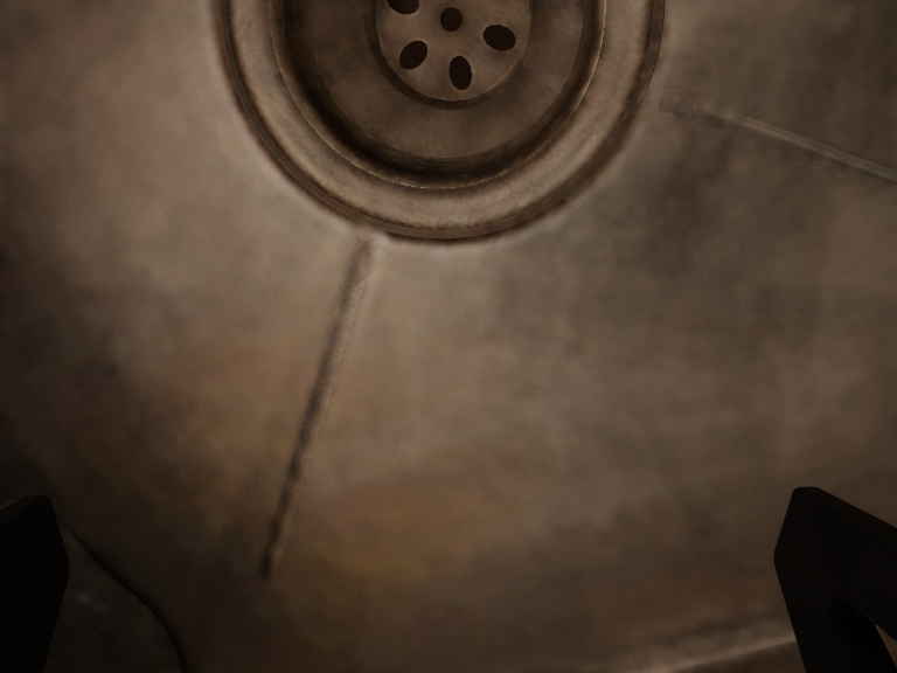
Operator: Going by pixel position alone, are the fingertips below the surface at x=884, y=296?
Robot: Yes.
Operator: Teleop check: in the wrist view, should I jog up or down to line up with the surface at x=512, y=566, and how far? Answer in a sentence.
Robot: You need 10.8 cm down.
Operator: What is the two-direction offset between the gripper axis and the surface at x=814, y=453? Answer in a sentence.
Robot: Aligning the claw with the surface at x=814, y=453 in the end effector's frame takes 10.5 cm right and 5.9 cm down.
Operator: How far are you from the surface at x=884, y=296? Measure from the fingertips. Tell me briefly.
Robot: Around 14.9 cm, I'd say.
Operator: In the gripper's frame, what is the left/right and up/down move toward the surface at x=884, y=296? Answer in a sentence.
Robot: It's 11.6 cm right and 1.5 cm down in the gripper's frame.
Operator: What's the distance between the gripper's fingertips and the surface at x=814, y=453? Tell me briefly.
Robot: approx 14.8 cm
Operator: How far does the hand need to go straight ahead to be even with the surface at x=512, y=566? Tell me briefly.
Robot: Around 9.5 cm forward.
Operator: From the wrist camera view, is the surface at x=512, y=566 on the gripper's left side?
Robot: No
